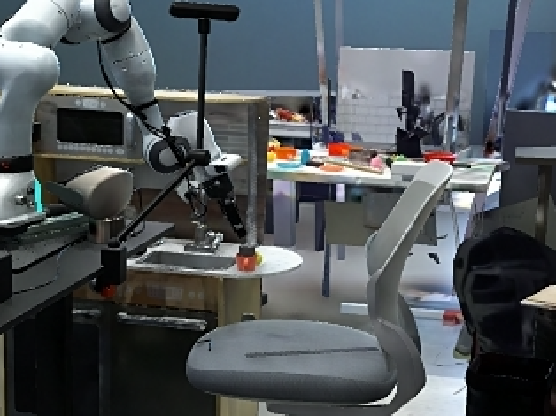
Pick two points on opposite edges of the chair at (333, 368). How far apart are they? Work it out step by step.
Actual span ≈ 54.1 cm
Edges: (187, 361), (424, 373)
Span in pixels = sqrt((424 - 187)^2 + (373 - 361)^2) = 237 px
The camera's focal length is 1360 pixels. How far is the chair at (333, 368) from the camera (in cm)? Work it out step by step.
Depth = focal length * actual span / span in pixels = 1360 * 54.1 / 237 = 310.4 cm
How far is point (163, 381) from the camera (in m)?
3.606
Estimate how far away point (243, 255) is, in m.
3.514
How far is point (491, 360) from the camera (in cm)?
340.2
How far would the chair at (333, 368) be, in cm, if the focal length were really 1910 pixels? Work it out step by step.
Depth = focal length * actual span / span in pixels = 1910 * 54.1 / 237 = 436.0 cm
